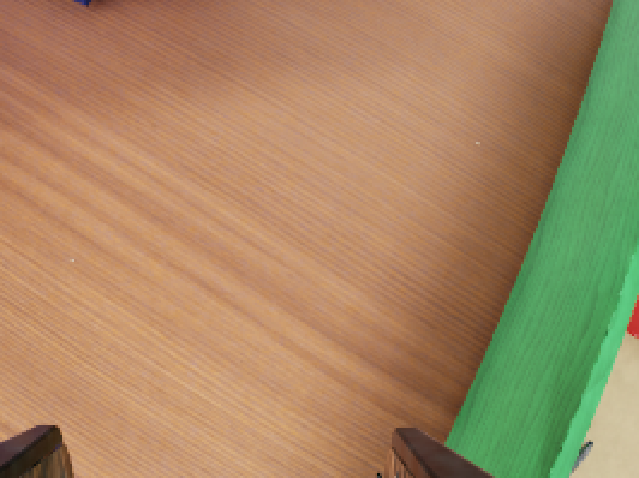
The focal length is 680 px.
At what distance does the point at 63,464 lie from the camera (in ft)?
0.244

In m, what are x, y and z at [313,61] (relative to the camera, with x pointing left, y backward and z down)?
(0.002, -0.245, -0.065)

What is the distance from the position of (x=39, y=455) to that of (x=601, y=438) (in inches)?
8.21

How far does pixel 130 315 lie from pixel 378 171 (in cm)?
9.8

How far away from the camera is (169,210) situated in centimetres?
22.6

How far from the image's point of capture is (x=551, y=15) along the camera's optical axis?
0.264 metres

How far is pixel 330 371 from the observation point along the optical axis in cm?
22.0

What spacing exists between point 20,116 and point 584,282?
0.639 ft

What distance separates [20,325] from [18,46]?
0.106 metres

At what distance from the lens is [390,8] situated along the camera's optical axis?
254mm

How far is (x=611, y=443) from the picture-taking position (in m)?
0.222

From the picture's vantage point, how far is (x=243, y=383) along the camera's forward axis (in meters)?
0.216

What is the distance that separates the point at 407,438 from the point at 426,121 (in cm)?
18.7

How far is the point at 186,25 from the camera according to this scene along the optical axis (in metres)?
0.242

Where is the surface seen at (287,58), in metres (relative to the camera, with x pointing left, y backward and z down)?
(0.011, -0.244, -0.066)

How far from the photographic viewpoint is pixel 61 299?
0.704ft

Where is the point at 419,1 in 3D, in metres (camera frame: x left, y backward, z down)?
(-0.040, -0.257, -0.094)
